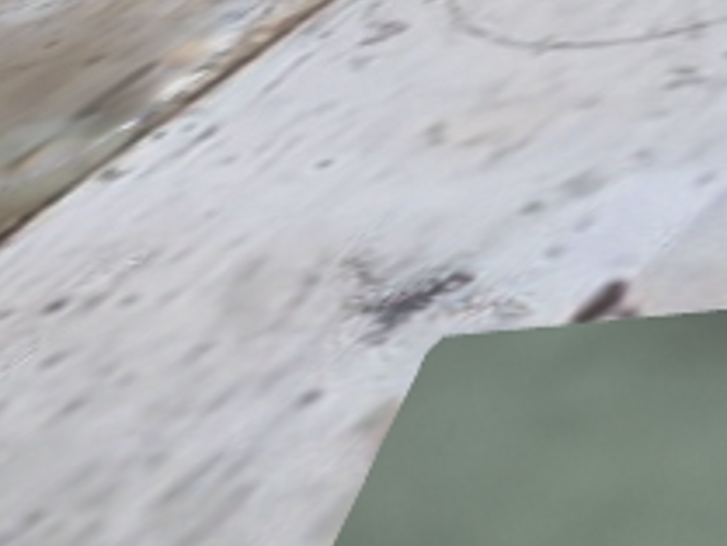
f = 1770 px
point 572,412 depth estimate: 12.3 cm
point 652,460 z distance from camera: 11.5 cm
point 370,537 depth: 11.9 cm
point 464,405 depth: 12.9 cm
3D dist point 572,412 to point 464,405: 0.9 cm
